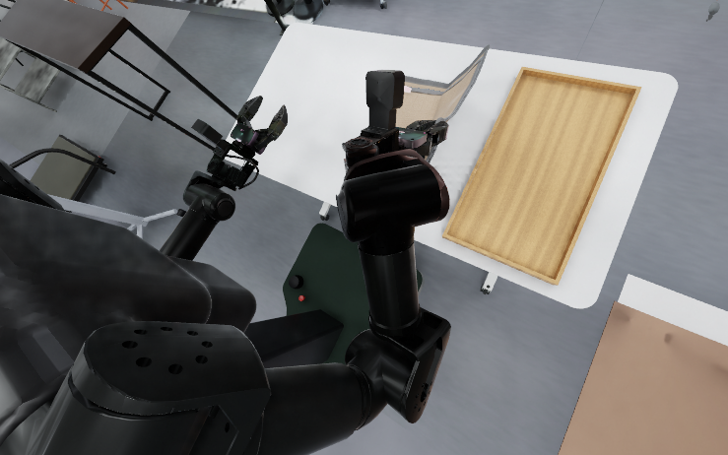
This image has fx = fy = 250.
camera range to the wooden tray at pixel column 566, row 132 ... 61.0 cm
distance between the spot at column 471, row 301 and the wooden tray at pixel column 566, row 132 ... 92.4 cm
the spot at column 665, row 250 distance from the spot at column 518, row 152 ... 112.7 cm
camera depth of the spot at column 339, row 296 ... 116.8 cm
